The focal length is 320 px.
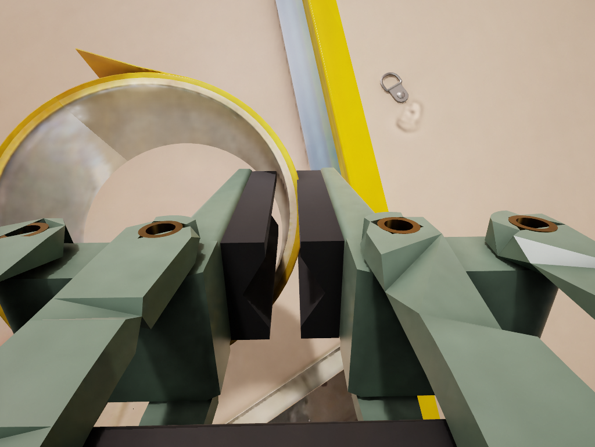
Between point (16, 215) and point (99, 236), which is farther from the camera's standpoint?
point (99, 236)

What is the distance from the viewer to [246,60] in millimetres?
224

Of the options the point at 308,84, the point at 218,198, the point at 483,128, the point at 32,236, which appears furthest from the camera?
the point at 308,84

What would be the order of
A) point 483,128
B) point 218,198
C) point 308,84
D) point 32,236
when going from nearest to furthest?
point 32,236 → point 218,198 → point 483,128 → point 308,84

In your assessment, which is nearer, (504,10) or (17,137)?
(17,137)

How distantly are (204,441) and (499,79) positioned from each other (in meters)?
0.236

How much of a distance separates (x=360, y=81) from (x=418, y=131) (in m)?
0.045

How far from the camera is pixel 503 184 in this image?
181 millimetres

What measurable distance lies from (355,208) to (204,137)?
0.263 ft

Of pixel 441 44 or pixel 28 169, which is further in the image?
pixel 441 44

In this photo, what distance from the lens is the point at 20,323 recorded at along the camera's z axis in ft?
0.151

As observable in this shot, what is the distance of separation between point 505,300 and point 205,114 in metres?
0.095

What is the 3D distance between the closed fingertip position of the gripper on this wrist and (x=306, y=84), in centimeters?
13.8

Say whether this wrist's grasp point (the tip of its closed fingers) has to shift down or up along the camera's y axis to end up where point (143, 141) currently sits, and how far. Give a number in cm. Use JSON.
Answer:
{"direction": "up", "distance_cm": 2.5}

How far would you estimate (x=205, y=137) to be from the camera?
12.4 cm

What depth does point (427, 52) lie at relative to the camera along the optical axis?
19.7 cm

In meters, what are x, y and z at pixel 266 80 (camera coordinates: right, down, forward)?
(-0.021, -0.098, 0.221)

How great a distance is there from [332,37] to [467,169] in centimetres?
11.3

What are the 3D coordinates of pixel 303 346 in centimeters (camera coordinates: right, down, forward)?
(0.3, 7.1, 18.8)

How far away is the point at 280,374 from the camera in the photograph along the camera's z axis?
0.605 feet

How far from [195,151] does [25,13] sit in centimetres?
16.3

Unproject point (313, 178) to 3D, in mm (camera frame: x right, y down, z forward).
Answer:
(4, -13, 91)

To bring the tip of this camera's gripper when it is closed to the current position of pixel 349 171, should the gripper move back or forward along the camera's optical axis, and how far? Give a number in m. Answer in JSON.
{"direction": "forward", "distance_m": 0.079}

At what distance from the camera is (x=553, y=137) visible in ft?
0.613

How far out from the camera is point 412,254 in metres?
0.041

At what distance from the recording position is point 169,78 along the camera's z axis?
9.1 centimetres

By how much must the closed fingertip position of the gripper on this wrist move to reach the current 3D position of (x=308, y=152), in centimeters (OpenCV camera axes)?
(1.0, -3.8, 10.0)
